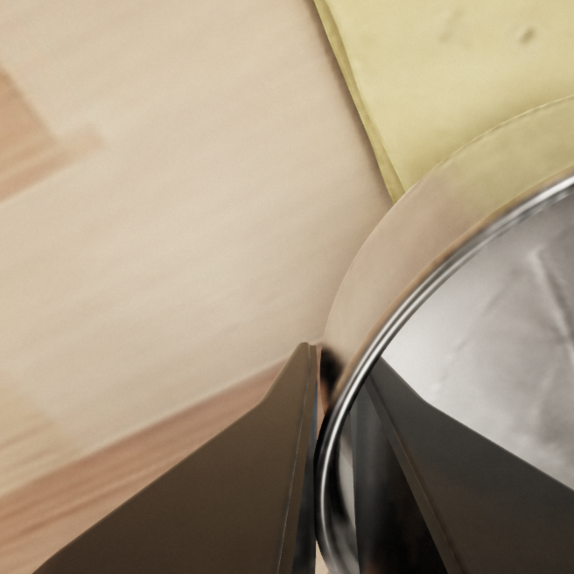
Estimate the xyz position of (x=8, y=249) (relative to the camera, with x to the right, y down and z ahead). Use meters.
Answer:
(-0.052, -0.007, 0.141)

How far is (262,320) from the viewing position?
157mm

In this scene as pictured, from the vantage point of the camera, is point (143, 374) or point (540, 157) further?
point (143, 374)

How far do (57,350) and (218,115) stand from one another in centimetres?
6.0

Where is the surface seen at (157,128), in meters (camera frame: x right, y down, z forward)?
(-0.023, -0.028, 0.132)

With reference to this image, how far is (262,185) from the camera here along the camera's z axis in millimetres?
141

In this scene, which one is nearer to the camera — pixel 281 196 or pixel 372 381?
pixel 372 381

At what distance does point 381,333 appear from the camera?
0.085m

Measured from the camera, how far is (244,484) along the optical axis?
7.0 centimetres

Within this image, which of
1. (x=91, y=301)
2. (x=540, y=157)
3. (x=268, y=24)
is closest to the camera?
(x=540, y=157)

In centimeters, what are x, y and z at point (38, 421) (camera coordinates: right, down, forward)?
(-5.4, 2.9, 16.4)

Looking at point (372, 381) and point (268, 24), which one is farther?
point (268, 24)

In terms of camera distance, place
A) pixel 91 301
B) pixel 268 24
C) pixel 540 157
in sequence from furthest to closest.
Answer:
1. pixel 91 301
2. pixel 268 24
3. pixel 540 157

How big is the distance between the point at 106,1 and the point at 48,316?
0.204ft

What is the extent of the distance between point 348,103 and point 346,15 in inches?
0.80

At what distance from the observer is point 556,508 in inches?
2.55

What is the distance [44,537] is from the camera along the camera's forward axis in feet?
0.604

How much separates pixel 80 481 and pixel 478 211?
0.124 m

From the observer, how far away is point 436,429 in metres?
0.083

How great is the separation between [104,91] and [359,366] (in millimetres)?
70

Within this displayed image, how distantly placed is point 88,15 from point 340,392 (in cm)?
7.5

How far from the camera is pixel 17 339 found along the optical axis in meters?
0.152

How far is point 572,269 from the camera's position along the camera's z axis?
0.119 meters
